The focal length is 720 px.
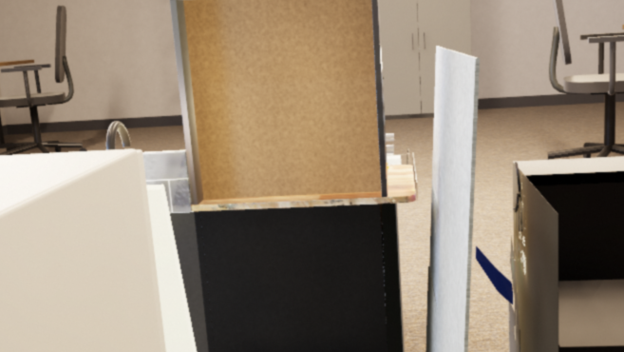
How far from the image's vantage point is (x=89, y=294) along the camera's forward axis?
503mm

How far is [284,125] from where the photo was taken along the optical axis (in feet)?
4.15

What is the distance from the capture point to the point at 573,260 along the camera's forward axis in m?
1.29

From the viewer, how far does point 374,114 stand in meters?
1.24

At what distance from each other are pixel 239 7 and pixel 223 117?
0.19m

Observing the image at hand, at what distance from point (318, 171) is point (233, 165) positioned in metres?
0.15

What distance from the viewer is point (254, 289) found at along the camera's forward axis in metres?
1.30

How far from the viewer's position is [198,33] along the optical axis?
49.10 inches

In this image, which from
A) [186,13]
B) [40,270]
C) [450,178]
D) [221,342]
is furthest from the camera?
[221,342]

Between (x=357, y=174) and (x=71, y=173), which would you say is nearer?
(x=71, y=173)

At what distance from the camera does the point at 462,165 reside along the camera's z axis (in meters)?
0.89

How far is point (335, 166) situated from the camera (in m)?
1.27

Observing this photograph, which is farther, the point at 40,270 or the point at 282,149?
the point at 282,149

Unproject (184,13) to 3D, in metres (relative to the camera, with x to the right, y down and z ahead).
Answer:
(-0.217, -0.276, 1.242)

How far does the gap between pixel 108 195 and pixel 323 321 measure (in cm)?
80.8

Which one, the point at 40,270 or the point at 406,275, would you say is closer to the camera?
the point at 40,270

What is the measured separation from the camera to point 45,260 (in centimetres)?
44.4

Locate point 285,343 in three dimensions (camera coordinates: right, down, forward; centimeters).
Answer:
(-4.8, 30.3, 131.1)

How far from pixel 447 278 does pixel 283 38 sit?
1.612 ft

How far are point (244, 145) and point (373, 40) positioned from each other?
0.29m

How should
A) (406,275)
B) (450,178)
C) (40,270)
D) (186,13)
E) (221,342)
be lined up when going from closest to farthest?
(40,270) → (450,178) → (186,13) → (221,342) → (406,275)

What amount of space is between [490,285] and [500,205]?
1.02 m

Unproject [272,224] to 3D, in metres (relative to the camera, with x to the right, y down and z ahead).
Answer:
(-0.070, 0.084, 1.268)
